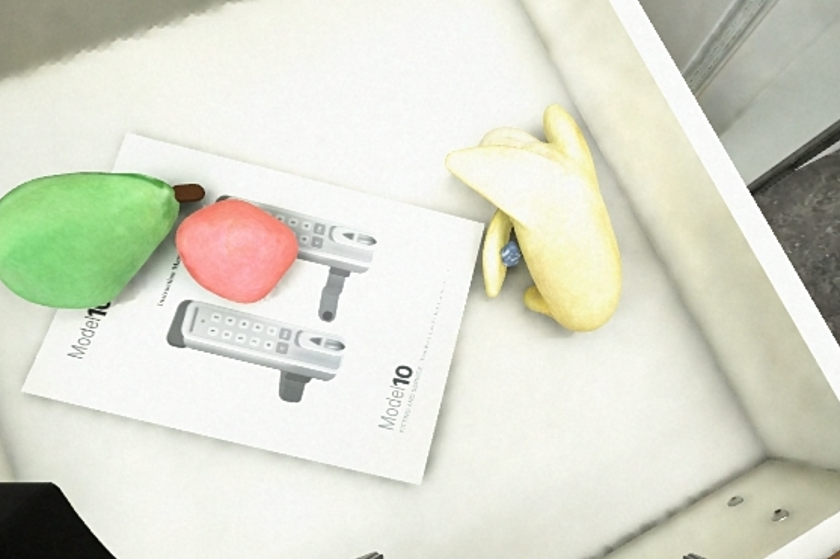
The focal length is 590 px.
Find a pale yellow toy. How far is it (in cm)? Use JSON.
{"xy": [554, 174], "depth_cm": 30.6}
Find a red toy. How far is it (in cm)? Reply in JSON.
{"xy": [248, 243], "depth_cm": 28.7}
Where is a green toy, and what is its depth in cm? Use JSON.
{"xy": [106, 214], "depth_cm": 28.6}
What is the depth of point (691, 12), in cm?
42.3
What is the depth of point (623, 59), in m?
0.302
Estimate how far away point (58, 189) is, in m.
0.277
